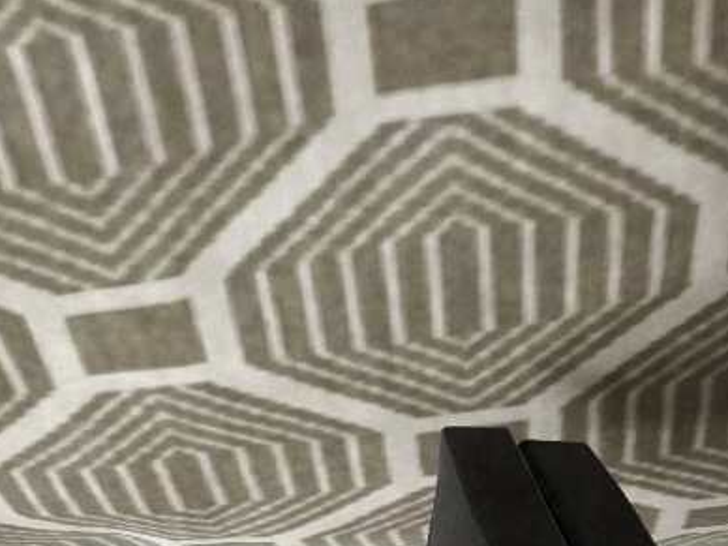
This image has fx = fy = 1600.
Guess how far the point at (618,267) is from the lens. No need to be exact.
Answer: In this image, the depth of the point at (618,267) is roughly 16 cm.
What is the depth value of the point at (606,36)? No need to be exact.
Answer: The range from the camera to the point at (606,36) is 14 cm.
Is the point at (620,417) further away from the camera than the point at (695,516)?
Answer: Nope.
